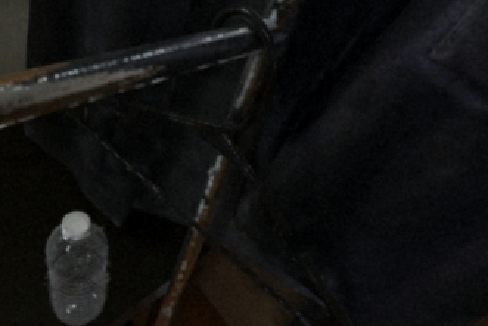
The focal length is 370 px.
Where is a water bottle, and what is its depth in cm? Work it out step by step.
Position in the image: (80, 267)
Opposite edges: (47, 275), (108, 273)
Size in the image = sqrt((108 - 47)^2 + (275 - 273)^2) = 61 px
Real size: about 6.9 cm
Depth = focal length * real size / size in the image = 370 * 6.9 / 61 = 41.9 cm
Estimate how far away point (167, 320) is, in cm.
64.4
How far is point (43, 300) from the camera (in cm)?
50.9
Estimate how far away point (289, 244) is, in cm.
39.0
